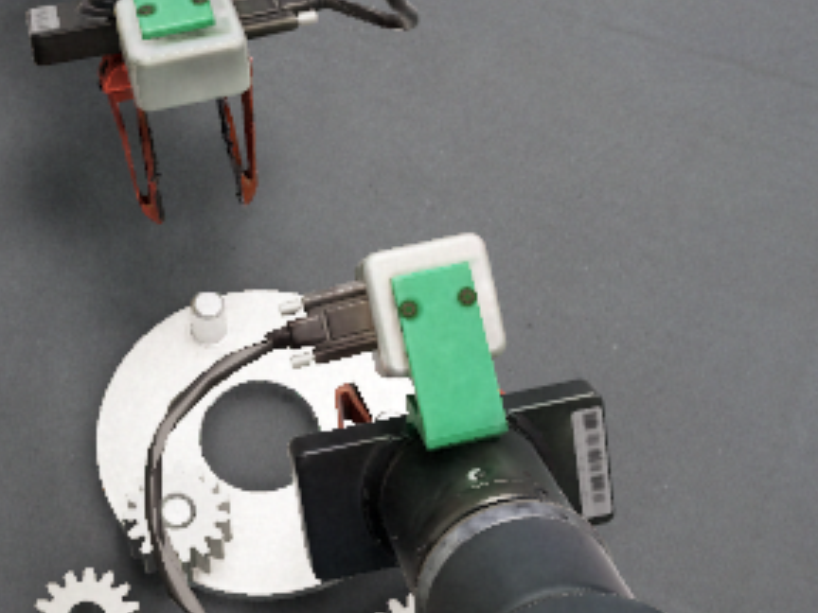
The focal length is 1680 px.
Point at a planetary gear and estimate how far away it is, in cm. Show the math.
Position in the image: (214, 515)
Edge pixels: (190, 471), (209, 575)
Span in pixels = √((209 - 190)² + (575 - 471)²) = 106 px
Actual span ≈ 4.2 cm
Distance = focal length × actual span / span in pixels = 1680 × 4.2 / 106 = 66.6 cm
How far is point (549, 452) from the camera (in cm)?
57.5
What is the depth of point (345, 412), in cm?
65.2
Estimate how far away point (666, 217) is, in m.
0.76
